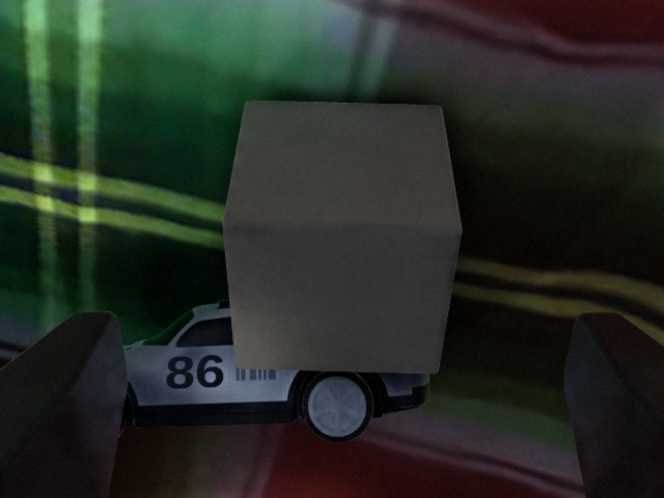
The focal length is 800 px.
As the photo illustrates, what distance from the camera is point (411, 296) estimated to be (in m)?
0.096

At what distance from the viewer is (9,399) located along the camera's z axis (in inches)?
2.68

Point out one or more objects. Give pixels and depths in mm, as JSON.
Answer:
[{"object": "grey-beige block", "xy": [314, 181], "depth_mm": 95}]

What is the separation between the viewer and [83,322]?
8.1 cm

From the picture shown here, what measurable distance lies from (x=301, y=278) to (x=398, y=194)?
0.015 m

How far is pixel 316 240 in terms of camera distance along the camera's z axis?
9.0cm

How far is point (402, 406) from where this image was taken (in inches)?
4.44

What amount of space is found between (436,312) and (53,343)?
0.147ft

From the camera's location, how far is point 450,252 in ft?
0.300

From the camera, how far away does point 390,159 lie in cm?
9.9

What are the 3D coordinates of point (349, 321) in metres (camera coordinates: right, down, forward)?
(0.002, 0.009, 0.099)

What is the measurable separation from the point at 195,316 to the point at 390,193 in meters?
0.041

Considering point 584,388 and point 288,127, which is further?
point 288,127

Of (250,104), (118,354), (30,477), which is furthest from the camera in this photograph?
(250,104)

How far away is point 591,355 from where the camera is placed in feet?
0.262

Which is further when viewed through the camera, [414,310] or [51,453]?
[414,310]

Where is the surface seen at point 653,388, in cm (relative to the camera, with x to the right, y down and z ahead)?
(2.8, 1.2, 7.0)

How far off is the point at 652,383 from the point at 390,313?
3.5 cm
